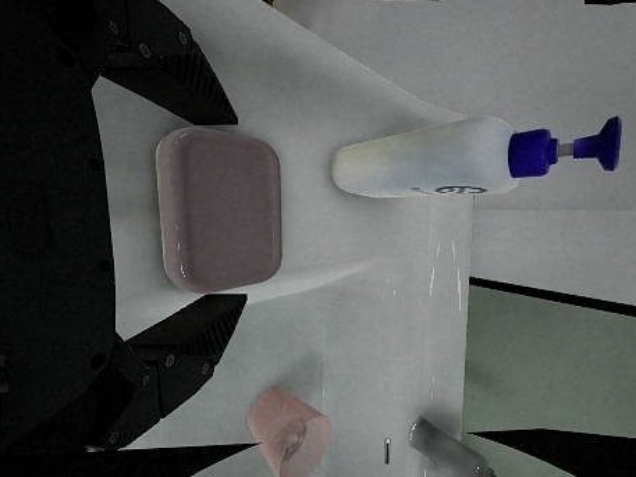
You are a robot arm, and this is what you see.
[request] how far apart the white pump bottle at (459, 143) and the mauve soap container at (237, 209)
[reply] ~15.0 cm
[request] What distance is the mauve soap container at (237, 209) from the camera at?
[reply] ~17.9 cm
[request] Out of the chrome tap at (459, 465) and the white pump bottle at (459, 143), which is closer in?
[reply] The white pump bottle
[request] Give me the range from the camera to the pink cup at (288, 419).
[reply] ~33.6 cm
